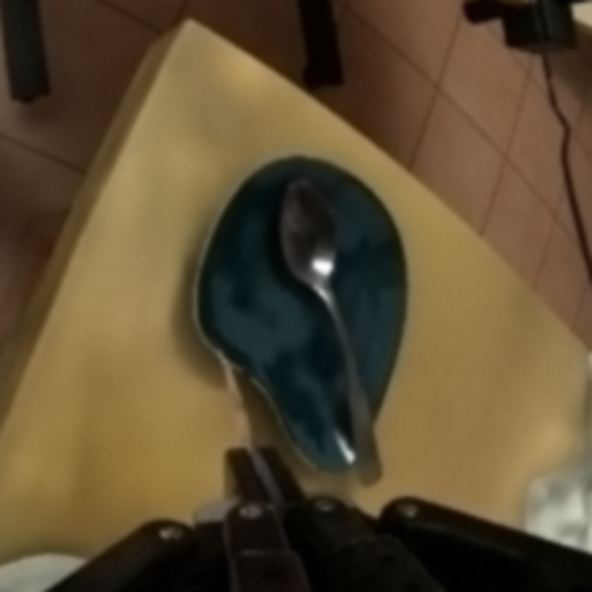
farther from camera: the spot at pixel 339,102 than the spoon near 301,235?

yes

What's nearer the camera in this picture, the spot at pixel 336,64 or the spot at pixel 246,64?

spot at pixel 246,64

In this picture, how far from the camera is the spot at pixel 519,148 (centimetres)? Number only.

181

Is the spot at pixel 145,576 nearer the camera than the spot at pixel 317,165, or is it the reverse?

spot at pixel 145,576

